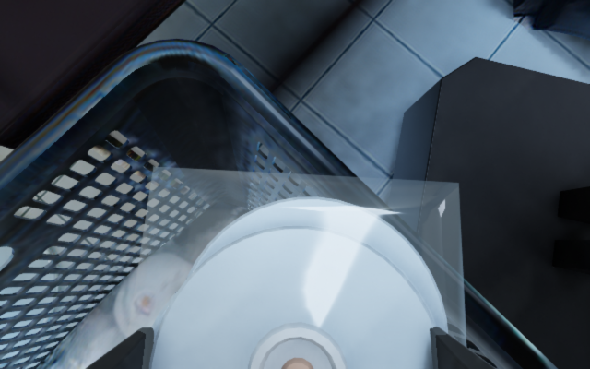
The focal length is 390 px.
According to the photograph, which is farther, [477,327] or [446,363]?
[477,327]

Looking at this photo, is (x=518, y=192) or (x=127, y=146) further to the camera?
(x=518, y=192)

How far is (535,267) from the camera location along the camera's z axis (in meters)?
0.729

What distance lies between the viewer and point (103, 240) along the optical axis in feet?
1.065

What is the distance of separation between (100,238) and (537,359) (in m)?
0.308

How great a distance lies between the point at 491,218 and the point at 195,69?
685 mm

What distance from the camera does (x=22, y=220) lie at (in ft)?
0.748

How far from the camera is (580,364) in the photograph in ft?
2.330

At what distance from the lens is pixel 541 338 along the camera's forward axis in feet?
2.334

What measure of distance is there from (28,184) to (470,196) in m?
0.711

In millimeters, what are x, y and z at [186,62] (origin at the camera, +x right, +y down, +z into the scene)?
(-57, -64, 207)

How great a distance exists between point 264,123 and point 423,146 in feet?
2.097

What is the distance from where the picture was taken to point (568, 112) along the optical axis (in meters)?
0.777

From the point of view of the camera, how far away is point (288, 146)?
0.205m

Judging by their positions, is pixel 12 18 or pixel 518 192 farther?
pixel 518 192

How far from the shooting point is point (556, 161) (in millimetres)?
760

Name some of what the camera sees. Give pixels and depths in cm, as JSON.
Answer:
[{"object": "dark plastic basket", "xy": [154, 101], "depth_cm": 23.6}]

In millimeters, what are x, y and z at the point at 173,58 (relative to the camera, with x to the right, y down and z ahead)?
(-64, -66, 206)
